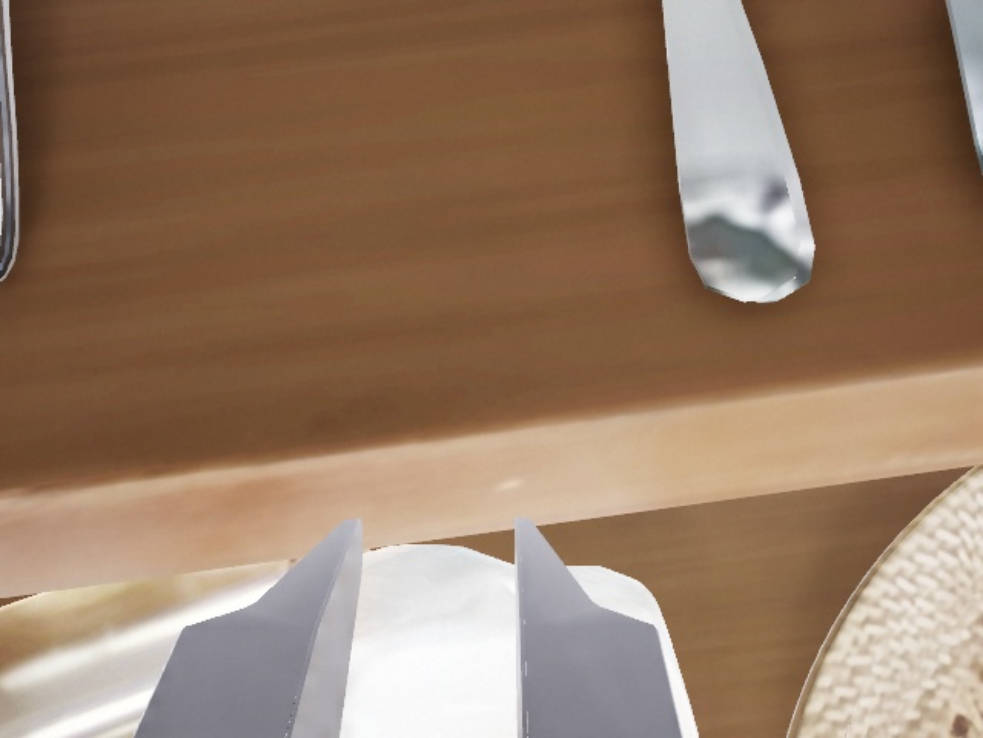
distance from fingertips to the surface at x=91, y=678 (cm) = 33
sideways and up-down gripper shift to the surface at x=893, y=711 (cm; count left and up as positive) = -17, -22
gripper move toward the silver spoon at pixel x=6, y=145 (cm; positive means left and up and forward) = 8, 3, 8
hand-cam up/down offset from the gripper's centerline to the spoon at pixel x=722, y=65 (cm; use signs: + is up) = 5
claw alignment to the surface at x=791, y=726 (cm; count left and up as positive) = -12, -21
